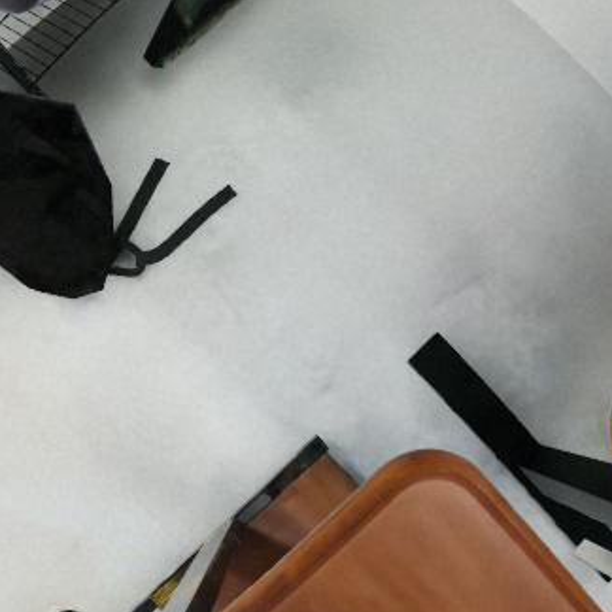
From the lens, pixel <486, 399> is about 84.9 centimeters away.
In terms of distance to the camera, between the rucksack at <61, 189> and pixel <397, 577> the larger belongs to the rucksack at <61, 189>.
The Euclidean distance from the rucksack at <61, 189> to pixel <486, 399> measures 77.5 centimeters.
